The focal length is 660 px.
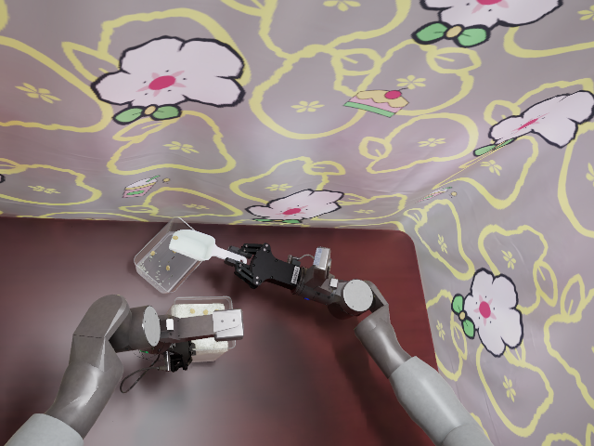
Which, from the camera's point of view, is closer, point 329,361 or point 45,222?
point 45,222

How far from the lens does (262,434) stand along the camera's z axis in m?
1.307

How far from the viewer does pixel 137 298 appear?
1318 mm

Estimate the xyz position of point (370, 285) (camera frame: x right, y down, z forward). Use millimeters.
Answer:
(150, 127, 1344)

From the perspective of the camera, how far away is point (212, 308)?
1.274m

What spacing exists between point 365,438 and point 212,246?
1.696ft

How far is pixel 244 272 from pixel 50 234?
391mm

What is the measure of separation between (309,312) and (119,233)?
1.435 feet

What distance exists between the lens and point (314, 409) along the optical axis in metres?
1.366

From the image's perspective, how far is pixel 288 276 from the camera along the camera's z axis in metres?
1.295

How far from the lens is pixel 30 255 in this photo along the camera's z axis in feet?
4.174

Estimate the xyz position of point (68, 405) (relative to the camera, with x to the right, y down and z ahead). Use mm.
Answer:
(-288, 230, 835)

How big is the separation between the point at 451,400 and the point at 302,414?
31.3 centimetres

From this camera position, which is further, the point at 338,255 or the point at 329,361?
the point at 338,255

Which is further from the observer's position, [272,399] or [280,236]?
[280,236]

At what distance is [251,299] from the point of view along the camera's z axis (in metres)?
1.407

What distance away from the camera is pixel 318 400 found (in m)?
1.377

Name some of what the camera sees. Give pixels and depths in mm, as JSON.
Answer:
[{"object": "white plastic scoop", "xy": [197, 240], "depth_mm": 1293}]
